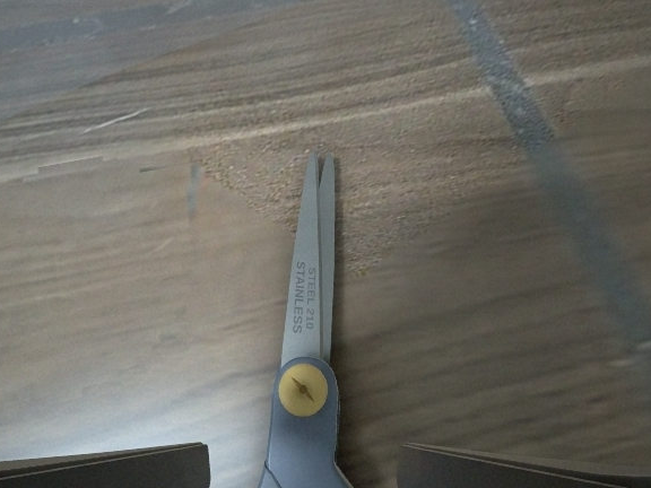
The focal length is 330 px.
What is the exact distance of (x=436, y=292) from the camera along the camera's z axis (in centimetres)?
13.7

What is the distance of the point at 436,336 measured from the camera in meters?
0.131

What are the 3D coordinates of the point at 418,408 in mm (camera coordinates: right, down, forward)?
(33, 59, 122)

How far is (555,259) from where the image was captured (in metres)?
0.144

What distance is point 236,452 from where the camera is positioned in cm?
11.4

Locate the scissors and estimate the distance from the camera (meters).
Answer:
(289, 434), 0.106 meters

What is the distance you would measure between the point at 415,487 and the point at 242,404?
70 mm

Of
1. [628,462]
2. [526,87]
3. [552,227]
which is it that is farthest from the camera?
[526,87]

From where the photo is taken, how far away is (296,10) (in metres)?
0.186

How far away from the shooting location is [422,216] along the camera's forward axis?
0.485 feet

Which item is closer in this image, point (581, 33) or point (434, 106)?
point (434, 106)

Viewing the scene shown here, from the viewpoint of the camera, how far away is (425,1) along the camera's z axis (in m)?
0.193

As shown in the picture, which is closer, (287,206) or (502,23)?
(287,206)

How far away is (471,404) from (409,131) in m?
0.119

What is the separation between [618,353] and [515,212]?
2.54 inches

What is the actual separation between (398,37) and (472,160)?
82 millimetres

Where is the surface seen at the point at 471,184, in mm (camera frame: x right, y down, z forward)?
(65, -27, 154)

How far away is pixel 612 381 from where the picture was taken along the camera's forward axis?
12.9cm
